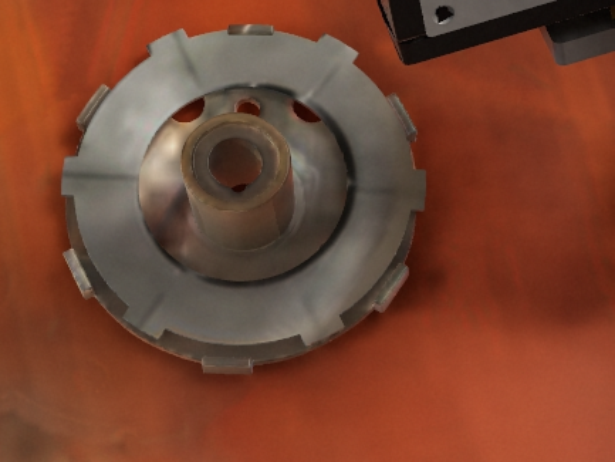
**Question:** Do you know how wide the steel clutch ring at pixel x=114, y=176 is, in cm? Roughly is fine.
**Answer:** 9

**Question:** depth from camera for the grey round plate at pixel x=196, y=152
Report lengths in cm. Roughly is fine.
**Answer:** 53

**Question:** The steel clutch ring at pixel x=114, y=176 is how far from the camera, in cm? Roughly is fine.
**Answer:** 56

